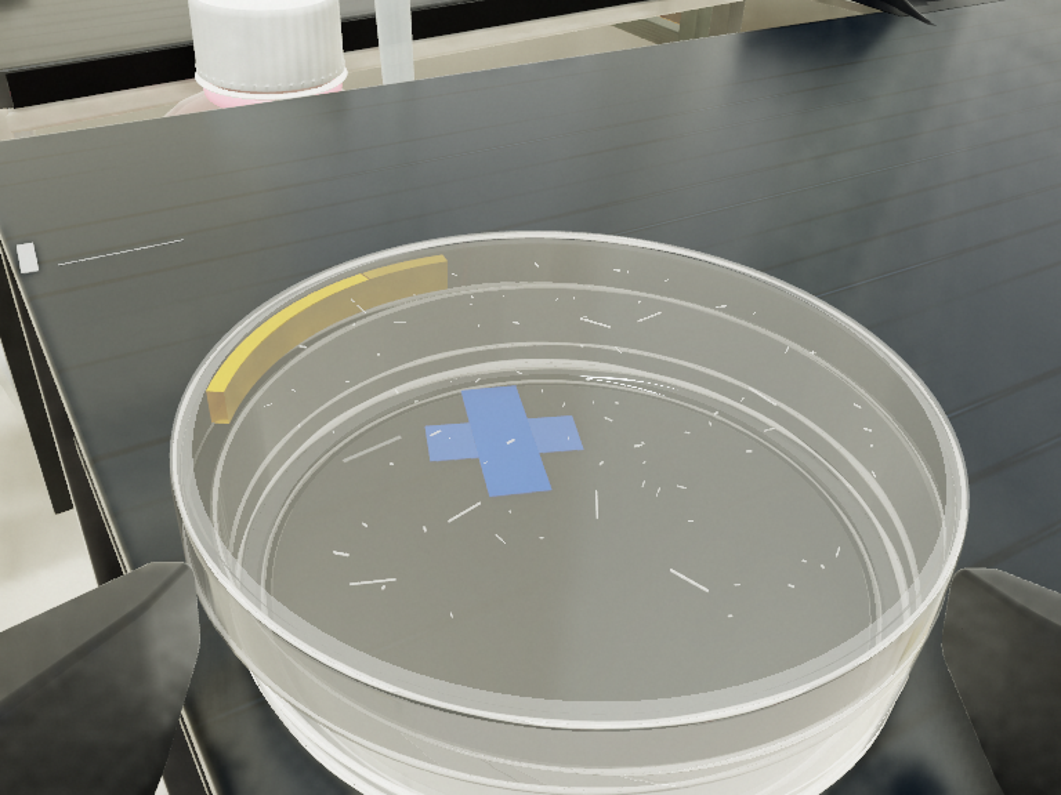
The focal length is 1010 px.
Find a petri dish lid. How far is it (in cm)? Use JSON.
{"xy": [702, 511], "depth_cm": 10.9}
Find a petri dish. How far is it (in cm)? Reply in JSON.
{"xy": [779, 774], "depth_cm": 9.6}
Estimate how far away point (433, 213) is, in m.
0.215
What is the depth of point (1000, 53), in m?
0.329
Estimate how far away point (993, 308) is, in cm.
19.3
